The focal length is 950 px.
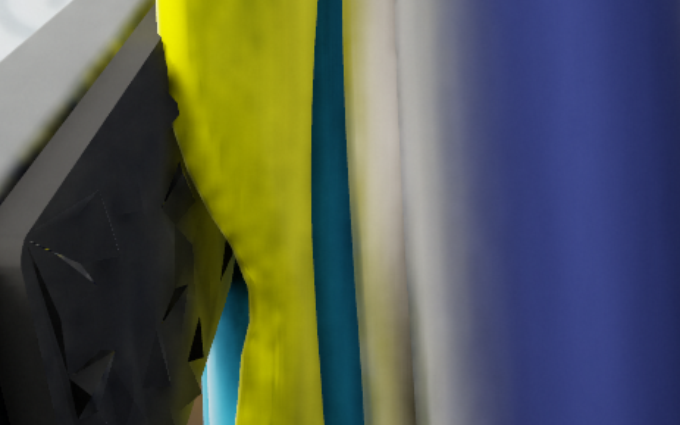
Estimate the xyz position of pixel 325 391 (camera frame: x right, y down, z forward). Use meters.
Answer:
(-0.001, 0.014, 0.074)

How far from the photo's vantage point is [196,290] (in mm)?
64

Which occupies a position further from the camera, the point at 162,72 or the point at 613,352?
the point at 162,72

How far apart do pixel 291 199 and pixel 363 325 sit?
0.012 m

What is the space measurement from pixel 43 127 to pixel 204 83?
0.048ft

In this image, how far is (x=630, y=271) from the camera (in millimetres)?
33

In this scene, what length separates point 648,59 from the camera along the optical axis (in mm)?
34

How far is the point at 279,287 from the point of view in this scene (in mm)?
65

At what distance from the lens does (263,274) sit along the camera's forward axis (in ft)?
0.209

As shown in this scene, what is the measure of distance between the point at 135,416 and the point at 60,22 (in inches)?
0.93

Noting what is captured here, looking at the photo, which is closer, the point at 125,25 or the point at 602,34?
the point at 602,34

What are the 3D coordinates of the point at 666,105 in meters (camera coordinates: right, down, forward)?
(0.012, -0.004, 0.034)

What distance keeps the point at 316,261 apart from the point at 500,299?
0.037m

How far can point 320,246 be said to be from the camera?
74 millimetres

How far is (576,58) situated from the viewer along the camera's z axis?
35 mm

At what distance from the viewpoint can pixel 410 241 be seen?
0.068 m

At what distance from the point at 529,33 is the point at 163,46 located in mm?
27

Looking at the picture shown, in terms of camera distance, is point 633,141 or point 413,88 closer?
point 633,141

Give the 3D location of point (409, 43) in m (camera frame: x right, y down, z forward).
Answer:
(0.004, -0.011, 0.061)

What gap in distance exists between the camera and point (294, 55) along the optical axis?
0.072 metres

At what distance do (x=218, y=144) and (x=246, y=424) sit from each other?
0.057ft
